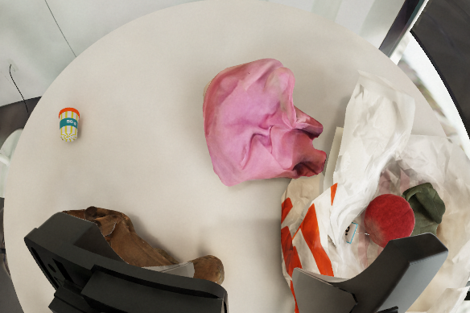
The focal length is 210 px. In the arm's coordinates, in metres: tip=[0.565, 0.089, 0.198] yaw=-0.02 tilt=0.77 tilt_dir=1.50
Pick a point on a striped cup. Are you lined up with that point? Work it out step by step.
Striped cup: at (69, 135)
Where the gripper would land if it went straight down: (240, 259)
Error right in the picture ≈ -0.312 m
Error up in the picture ≈ 0.147 m
Picture right, in the arm's axes = (cos(yaw), sin(yaw)) = (cos(-0.02), sin(-0.02)) = (1.000, -0.020)
Picture up, in the arm's axes = (-sin(yaw), cos(yaw)) = (0.020, 1.000)
Move = error right × picture right + error up × picture up = -0.312 × (1.000, -0.020) + 0.147 × (0.020, 1.000) = (-0.309, 0.153) m
Goal = tip + move = (0.565, 0.089) + (-0.309, 0.153) = (0.256, 0.242) m
Distance to move = √((-0.309)² + 0.153²) = 0.345 m
Lined up (within 0.02 m)? 0.345 ≥ 0.02, so no
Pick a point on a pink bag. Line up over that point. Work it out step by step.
Pink bag: at (245, 140)
Where the gripper would land if it went straight down: (240, 259)
Error right in the picture ≈ -0.003 m
Error up in the picture ≈ 0.123 m
Picture right, in the arm's axes = (cos(yaw), sin(yaw)) = (cos(-0.02), sin(-0.02)) = (1.000, -0.020)
Picture up, in the arm's axes = (-sin(yaw), cos(yaw)) = (0.020, 1.000)
Move = error right × picture right + error up × picture up = -0.003 × (1.000, -0.020) + 0.123 × (0.020, 1.000) = (-0.001, 0.123) m
Goal = tip + move = (0.565, 0.089) + (-0.001, 0.123) = (0.564, 0.212) m
Distance to move = √((-0.001)² + 0.123²) = 0.123 m
Lined up already (within 0.02 m)? 0.123 ≥ 0.02, so no
